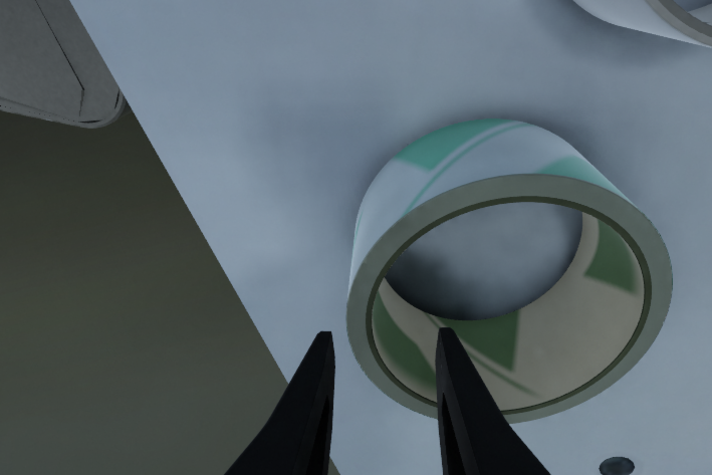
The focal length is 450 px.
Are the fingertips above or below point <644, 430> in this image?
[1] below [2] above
2
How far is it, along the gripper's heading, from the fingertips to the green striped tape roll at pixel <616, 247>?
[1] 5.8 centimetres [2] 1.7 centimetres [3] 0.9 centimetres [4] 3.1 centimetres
4
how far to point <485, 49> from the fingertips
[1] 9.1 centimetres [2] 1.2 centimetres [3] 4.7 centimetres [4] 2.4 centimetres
1
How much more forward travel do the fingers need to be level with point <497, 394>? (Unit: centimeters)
1.1 centimetres.
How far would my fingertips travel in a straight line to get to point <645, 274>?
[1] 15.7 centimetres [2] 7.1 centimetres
2
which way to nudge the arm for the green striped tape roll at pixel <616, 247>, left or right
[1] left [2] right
2
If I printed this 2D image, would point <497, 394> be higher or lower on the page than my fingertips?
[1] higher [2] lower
2
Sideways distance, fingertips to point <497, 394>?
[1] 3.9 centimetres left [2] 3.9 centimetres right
2
